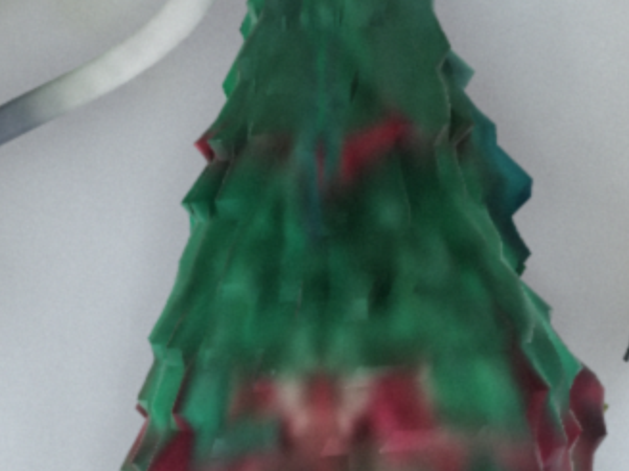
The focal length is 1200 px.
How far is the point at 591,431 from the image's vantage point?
0.143 metres

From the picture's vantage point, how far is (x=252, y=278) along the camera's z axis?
0.131 metres

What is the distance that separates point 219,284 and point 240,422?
1.6 centimetres

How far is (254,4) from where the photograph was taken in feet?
0.471

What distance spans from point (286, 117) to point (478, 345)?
0.033 m

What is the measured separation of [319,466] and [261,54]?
0.048m

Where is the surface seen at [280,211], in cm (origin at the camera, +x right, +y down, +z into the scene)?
(-0.4, -0.3, 13.2)

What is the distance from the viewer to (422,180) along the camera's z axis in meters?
0.135

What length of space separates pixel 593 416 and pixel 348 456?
36mm

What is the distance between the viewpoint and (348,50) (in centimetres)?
13.6

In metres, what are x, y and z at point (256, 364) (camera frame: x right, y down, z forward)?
(-0.006, 0.014, 0.129)

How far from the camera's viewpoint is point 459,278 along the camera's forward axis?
5.14 inches

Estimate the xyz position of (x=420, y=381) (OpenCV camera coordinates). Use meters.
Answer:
(0.011, 0.015, 0.125)

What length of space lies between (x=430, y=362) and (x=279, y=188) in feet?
0.084

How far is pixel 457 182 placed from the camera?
13.8 centimetres

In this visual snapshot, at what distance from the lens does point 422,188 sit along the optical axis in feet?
0.442

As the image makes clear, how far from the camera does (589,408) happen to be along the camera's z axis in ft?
0.475
